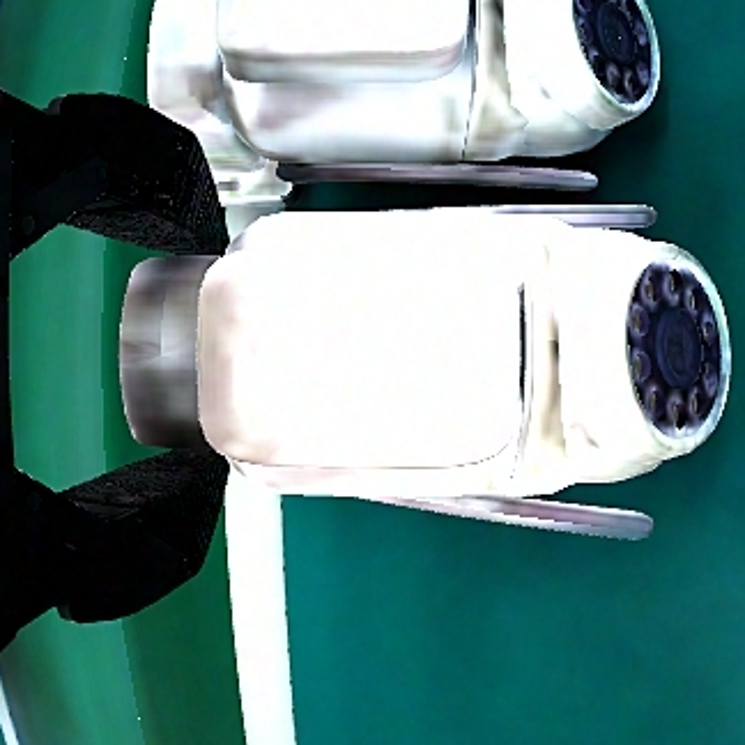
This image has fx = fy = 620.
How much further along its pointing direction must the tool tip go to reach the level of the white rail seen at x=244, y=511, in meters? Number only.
0.104

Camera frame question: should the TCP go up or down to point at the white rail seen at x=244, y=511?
down

